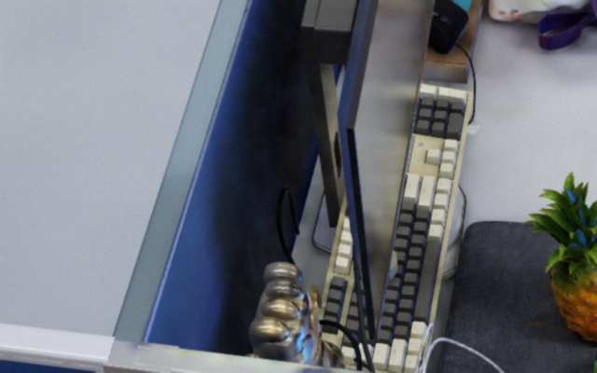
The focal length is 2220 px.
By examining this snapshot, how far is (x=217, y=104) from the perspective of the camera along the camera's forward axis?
7.566 feet

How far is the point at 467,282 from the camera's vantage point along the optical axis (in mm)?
2648

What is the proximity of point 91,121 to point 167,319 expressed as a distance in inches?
29.32

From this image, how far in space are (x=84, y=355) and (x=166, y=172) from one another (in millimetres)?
234

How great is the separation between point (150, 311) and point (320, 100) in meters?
0.499

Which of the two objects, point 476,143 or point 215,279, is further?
point 476,143

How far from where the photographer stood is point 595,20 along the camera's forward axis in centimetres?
289.7

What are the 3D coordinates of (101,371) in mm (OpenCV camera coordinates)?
(-188, 177, 2120)

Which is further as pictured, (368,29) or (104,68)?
(104,68)

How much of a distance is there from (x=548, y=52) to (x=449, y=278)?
385 mm

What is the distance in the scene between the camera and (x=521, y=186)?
276.3 cm

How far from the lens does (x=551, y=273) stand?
2.560 meters

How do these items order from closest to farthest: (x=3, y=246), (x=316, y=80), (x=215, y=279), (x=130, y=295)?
(x=130, y=295), (x=215, y=279), (x=316, y=80), (x=3, y=246)

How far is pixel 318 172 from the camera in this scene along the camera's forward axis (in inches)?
110.66

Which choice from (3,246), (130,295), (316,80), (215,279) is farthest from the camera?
(3,246)

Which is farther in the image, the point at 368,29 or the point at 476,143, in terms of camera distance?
the point at 476,143

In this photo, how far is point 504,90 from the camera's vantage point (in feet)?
9.402

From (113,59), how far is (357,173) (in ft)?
2.741

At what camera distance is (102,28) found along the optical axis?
3.007 meters

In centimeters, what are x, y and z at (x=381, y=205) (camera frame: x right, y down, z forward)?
(9.0, 2.1, 239.9)

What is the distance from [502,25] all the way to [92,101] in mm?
550

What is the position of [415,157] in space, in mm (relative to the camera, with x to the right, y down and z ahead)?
(145, -37, 2758)

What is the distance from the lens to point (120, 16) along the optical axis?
3.018 metres
